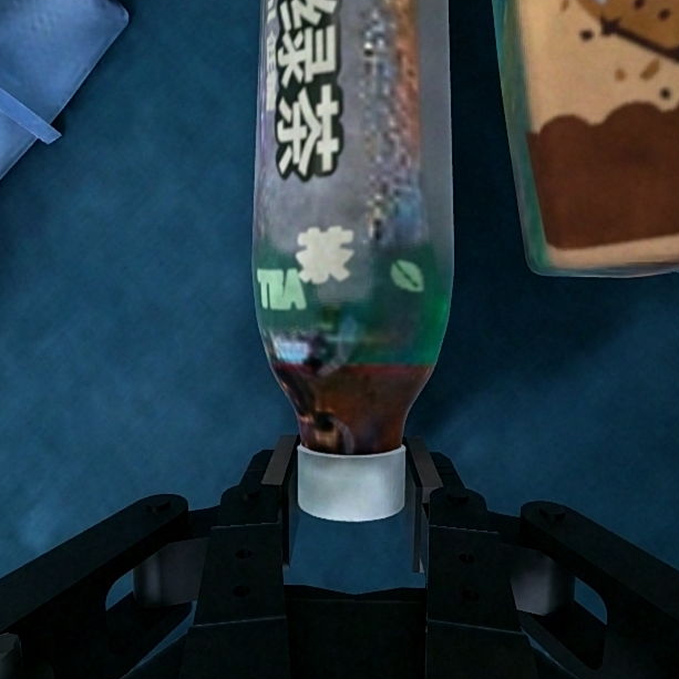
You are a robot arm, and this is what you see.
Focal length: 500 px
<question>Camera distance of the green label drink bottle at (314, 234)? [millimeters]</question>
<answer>Around 117 mm.</answer>
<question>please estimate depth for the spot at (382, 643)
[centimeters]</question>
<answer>7 cm from the camera.</answer>
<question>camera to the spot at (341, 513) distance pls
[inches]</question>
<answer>Depth: 5 in.</answer>
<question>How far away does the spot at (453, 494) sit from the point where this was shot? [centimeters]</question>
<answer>About 11 cm from the camera.</answer>
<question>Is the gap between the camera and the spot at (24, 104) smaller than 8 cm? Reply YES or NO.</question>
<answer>NO</answer>
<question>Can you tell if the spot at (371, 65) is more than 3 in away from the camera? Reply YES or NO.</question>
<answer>YES</answer>
